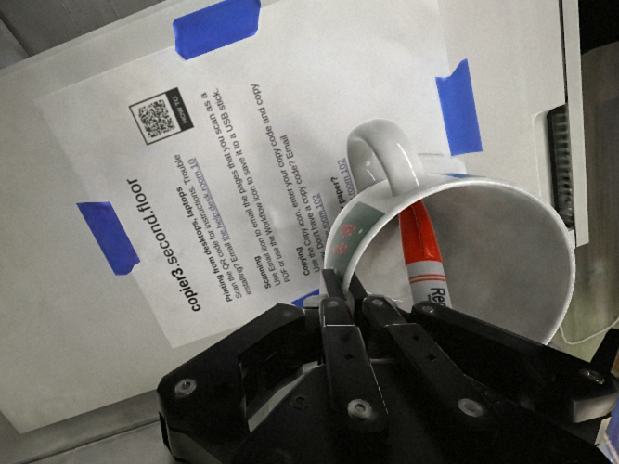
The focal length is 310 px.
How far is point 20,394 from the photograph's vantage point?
26.5 centimetres

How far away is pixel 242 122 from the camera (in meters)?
0.225

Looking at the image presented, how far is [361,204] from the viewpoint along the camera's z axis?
0.173 metres

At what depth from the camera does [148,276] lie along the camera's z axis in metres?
0.248

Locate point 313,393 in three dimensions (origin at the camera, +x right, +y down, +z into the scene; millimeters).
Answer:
(1, 44, 83)

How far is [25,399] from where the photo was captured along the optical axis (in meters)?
0.266

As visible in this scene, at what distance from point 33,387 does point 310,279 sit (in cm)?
27.1

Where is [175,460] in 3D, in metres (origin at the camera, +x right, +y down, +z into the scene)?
(-0.036, 0.061, 0.079)

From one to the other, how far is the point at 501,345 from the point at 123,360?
0.959ft

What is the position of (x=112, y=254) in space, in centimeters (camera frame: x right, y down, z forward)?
(-15.8, 1.8, 23.9)

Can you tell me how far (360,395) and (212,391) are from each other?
0.038 metres

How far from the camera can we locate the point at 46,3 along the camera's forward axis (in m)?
0.252

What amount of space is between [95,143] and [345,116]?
0.597 ft

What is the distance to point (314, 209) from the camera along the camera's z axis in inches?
9.67

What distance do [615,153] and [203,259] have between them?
5.657ft

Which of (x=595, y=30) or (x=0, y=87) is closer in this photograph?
(x=0, y=87)

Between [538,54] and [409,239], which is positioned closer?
[409,239]

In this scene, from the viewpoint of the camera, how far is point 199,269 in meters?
0.251

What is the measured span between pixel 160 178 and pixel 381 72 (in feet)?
0.584

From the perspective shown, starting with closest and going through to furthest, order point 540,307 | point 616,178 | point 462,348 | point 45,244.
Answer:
point 462,348
point 540,307
point 45,244
point 616,178

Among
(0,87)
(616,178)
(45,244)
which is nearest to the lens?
(0,87)

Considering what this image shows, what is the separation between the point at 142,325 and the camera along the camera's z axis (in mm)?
259
